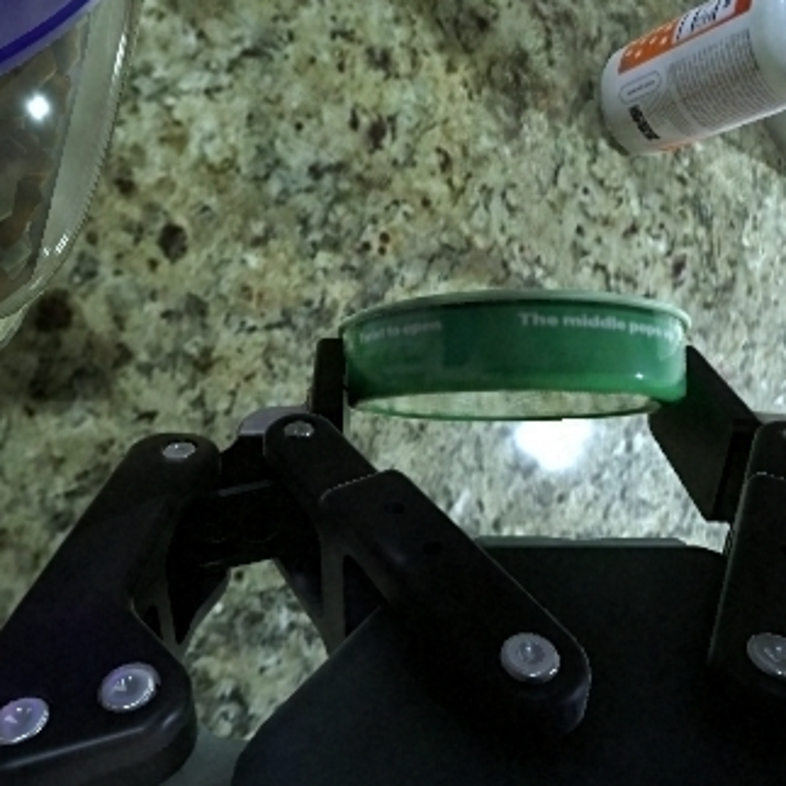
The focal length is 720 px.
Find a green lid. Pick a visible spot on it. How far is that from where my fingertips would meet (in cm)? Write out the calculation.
Where the fingertips would meet: at (496, 367), depth ≈ 17.1 cm
Green lid: at (502, 358), depth ≈ 12.1 cm
Forward = object depth - fingertip depth = 12.1 - 17.1 = -5.0 cm
Right of the fingertips ≈ -0.6 cm
Down from the fingertips ≈ -0.1 cm
Total distance = sqrt(forward^2 + right^2 + down^2) = sqrt((-5.0)^2 + (-0.6)^2 + (-0.1)^2) = 5.0 cm
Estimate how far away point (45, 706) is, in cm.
7.0
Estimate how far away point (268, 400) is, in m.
0.242
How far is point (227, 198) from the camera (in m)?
0.236
